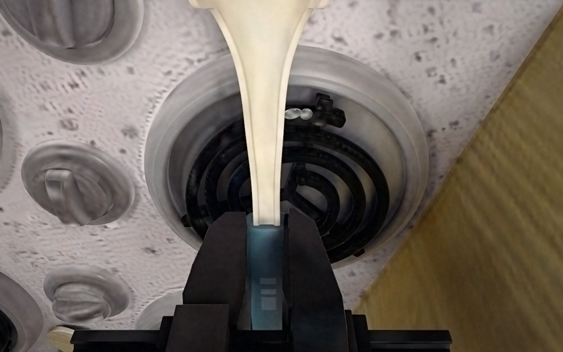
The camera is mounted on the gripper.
Give me the side offset to the stove knob located at <67, 191>, measured from the fingertips.
a: 9.4 cm right
b: 9.4 cm left
b: 9.4 cm left
How far forward must the end effector still travel before its fingertips come level with the stove knob located at <67, 191>?
a: 4.4 cm
b: 42.2 cm
c: 9.4 cm
d: 19.9 cm
a: 4.4 cm
